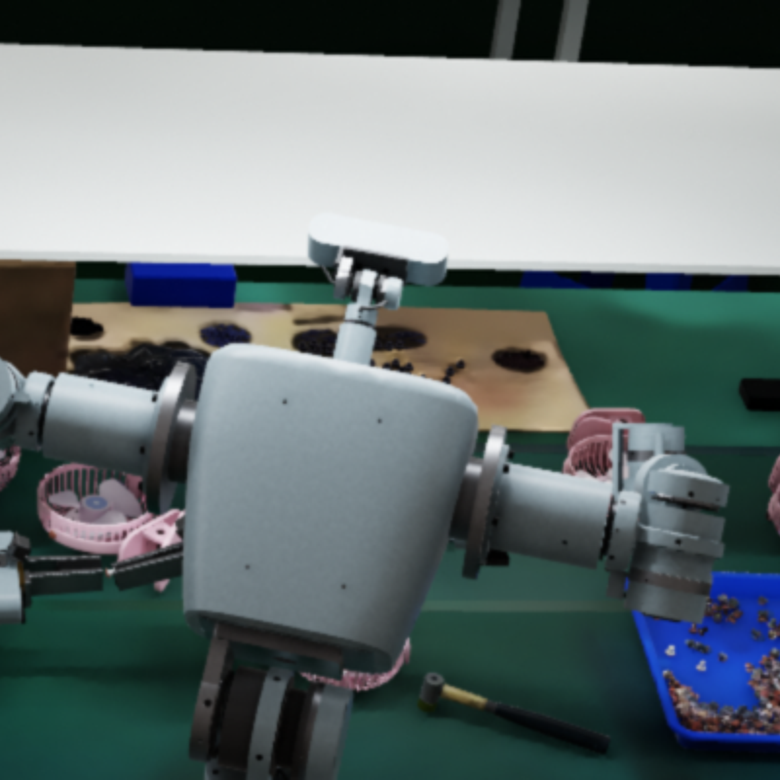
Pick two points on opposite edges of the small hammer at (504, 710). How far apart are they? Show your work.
True size ≈ 23.5 cm
Edges: (421, 690), (608, 735)
Apparent size = sqrt((608 - 421)^2 + (735 - 690)^2) = 192 px
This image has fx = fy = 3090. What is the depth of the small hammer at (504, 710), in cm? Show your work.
Distance from the camera = focal length * true size / apparent size = 3090 * 23.5 / 192 = 378.2 cm
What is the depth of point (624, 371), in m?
4.611
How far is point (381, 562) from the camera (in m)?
3.194
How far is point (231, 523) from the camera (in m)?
3.215
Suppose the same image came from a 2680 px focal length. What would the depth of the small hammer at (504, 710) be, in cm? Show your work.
Distance from the camera = focal length * true size / apparent size = 2680 * 23.5 / 192 = 328.0 cm
